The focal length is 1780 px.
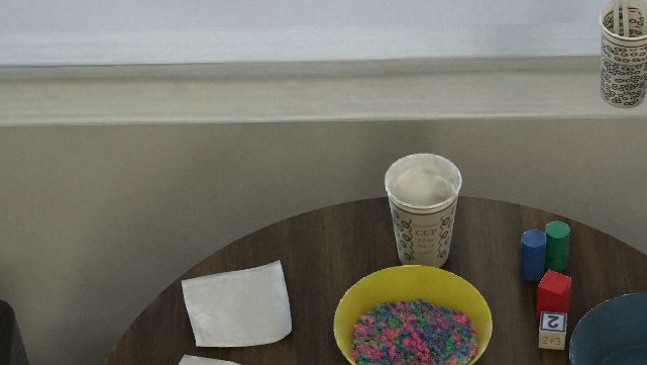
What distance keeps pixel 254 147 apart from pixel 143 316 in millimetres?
592

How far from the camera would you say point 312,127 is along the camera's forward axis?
2602 millimetres

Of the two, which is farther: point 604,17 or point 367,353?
point 604,17

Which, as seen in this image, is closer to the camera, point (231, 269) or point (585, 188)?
point (231, 269)

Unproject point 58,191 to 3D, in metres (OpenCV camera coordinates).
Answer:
(-0.403, 0.014, 2.712)

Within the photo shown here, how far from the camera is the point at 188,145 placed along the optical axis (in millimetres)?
2635

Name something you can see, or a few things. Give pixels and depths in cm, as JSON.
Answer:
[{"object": "yellow bowl", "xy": [356, 305], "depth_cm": 202.5}, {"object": "napkin", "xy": [250, 307], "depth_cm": 209.1}, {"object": "number block", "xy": [553, 335], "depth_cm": 200.8}, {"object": "red block", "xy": [547, 295], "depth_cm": 201.9}, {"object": "paper cup", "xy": [420, 198], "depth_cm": 212.8}]

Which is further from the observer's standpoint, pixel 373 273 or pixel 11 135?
pixel 11 135

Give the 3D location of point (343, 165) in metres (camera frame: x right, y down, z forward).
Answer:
(0.030, -0.026, 2.654)

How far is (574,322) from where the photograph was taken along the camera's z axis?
205.3 cm

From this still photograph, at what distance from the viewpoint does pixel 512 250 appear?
2.139 meters

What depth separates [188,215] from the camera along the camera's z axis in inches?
107.88

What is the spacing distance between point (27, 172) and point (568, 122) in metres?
0.810

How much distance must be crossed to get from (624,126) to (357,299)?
71.6 centimetres

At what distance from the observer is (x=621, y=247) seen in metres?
2.134

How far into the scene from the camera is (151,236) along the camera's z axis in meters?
2.774

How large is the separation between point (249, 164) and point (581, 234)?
0.664m

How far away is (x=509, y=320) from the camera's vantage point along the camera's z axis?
2060mm
